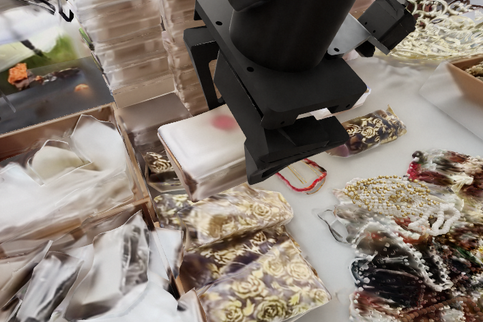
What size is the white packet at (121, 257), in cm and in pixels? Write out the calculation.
True size: about 11.5 cm
Edge pixels: (98, 317), (141, 209)
Apparent size = sqrt((141 - 98)^2 + (317 - 209)^2) = 116 px
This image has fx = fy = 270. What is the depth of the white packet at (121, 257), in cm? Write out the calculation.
Depth = focal length * true size / apparent size = 270 * 11.5 / 116 = 26.8 cm
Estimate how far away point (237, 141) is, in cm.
21.7
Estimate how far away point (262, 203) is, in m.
0.332
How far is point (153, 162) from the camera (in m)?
0.394
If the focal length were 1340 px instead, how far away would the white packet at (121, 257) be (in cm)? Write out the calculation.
Depth = focal length * true size / apparent size = 1340 * 11.5 / 116 = 132.8 cm
